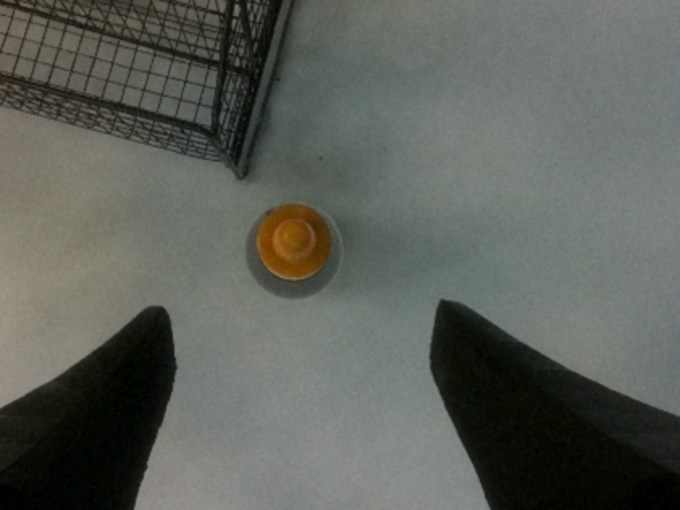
remaining gripper advance to the black wire rack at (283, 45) in inches?
10.5
Looking at the wrist camera feed, what's the up/down separation between the black wire rack and the gripper's pointing line in inches?
2.9 up
18 inches forward along the gripper axis — would that still leave it short of the point at (511, 179)? Write 1 for yes and 0 for no.
0
